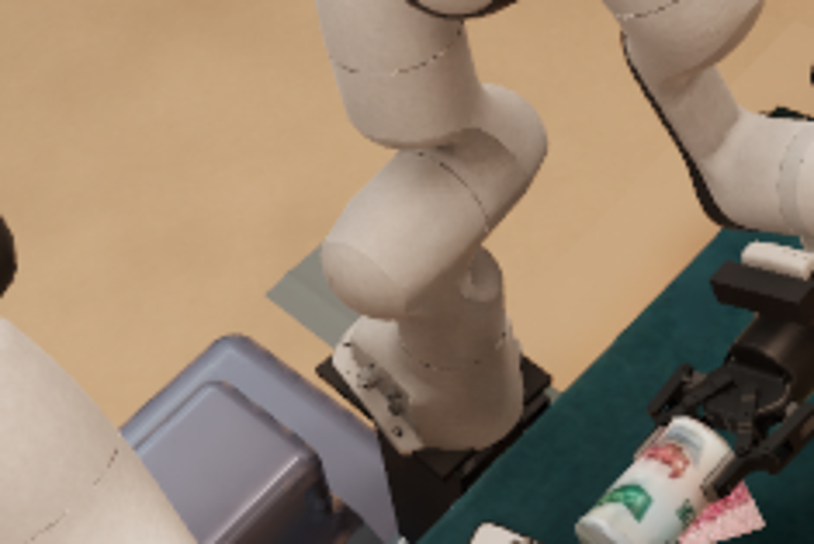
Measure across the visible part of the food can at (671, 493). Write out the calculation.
Physical size ≈ 6.2 cm
Edges: (636, 461), (697, 516)
Size in pixels = √((697 − 636)² + (516 − 461)²) = 82 px
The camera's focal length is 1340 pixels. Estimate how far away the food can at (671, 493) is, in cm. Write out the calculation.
Distance = focal length × physical size ÷ size in pixels = 1340 × 6.2 ÷ 82 = 101.3 cm
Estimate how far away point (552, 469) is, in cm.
141.6
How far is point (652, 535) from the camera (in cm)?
101.2
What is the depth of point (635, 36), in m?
0.965
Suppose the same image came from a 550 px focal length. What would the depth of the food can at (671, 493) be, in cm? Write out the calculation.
Distance = focal length × physical size ÷ size in pixels = 550 × 6.2 ÷ 82 = 41.6 cm
